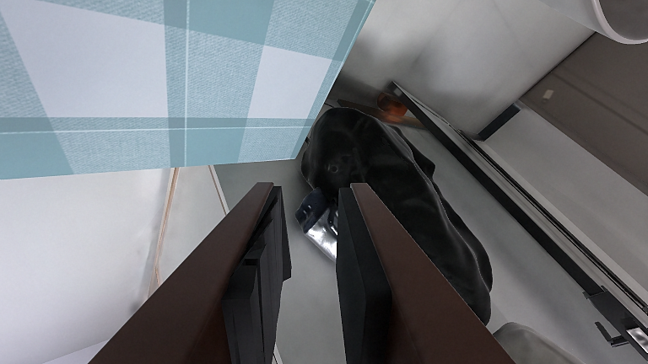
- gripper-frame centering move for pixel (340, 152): right 40 millimetres; down 53 millimetres
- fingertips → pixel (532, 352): 381 millimetres
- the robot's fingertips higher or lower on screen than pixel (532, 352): higher
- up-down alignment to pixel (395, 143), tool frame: down 45 millimetres
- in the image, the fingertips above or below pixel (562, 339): above
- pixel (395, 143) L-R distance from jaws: right 142 millimetres
